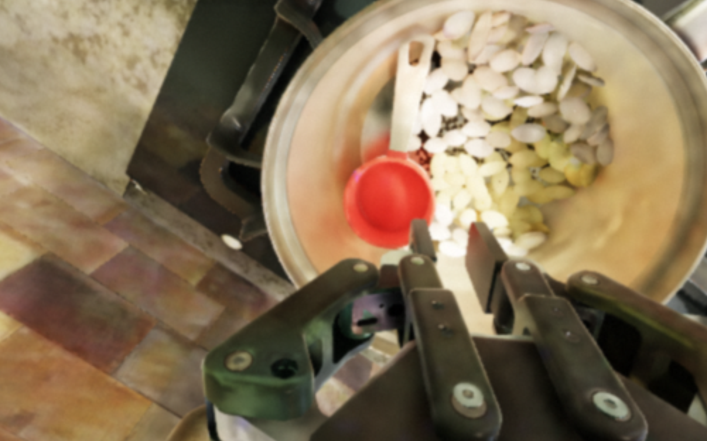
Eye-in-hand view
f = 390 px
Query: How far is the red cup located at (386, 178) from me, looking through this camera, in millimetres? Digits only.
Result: 245
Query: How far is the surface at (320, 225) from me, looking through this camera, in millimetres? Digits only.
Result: 220
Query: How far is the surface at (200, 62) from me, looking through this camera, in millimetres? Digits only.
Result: 299
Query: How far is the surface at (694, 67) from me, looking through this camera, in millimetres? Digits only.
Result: 118
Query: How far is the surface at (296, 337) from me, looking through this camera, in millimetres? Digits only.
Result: 92
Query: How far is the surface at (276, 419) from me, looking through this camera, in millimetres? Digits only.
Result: 80
